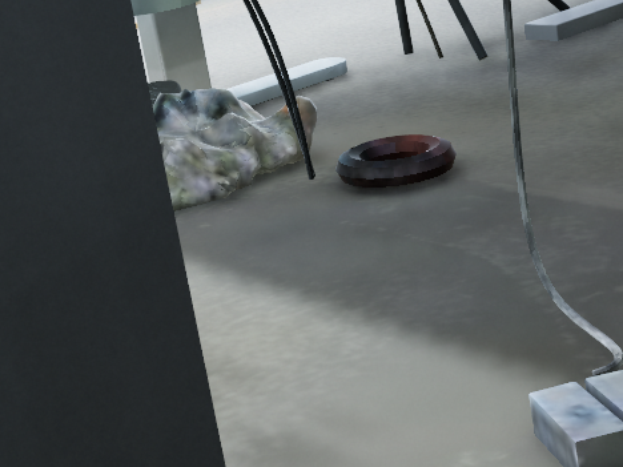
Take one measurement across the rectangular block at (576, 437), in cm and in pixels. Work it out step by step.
Real size ≈ 4.5 cm
Edge pixels: (555, 456), (608, 409)
Apparent size = √((608 - 555)² + (456 - 409)²) = 71 px
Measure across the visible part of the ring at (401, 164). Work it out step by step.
Real size ≈ 13.8 cm
Edge pixels: (335, 170), (456, 152)
Apparent size = √((456 - 335)² + (170 - 152)²) = 122 px
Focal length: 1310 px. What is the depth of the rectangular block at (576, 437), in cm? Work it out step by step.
Depth = focal length × real size / apparent size = 1310 × 4.5 / 71 = 83.0 cm
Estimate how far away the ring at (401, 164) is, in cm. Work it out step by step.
Depth = focal length × real size / apparent size = 1310 × 13.8 / 122 = 148.2 cm
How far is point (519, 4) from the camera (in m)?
2.447
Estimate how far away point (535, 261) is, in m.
1.019
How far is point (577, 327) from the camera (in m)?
1.014
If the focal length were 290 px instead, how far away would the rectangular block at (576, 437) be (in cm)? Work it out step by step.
Depth = focal length × real size / apparent size = 290 × 4.5 / 71 = 18.4 cm
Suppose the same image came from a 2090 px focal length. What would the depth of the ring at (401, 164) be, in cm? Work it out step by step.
Depth = focal length × real size / apparent size = 2090 × 13.8 / 122 = 236.4 cm
